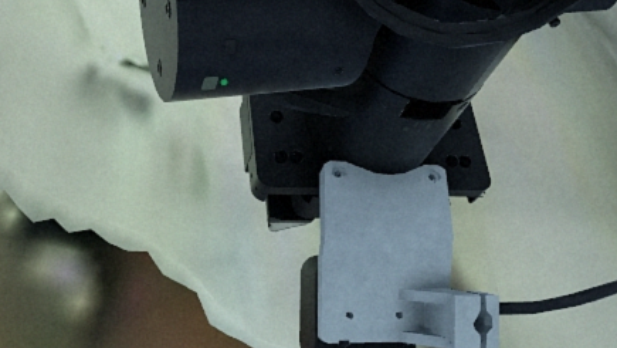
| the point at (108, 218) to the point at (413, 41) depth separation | 14 centimetres |
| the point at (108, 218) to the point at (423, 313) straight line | 17 centimetres |
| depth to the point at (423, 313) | 29 centimetres |
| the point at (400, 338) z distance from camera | 28 centimetres |
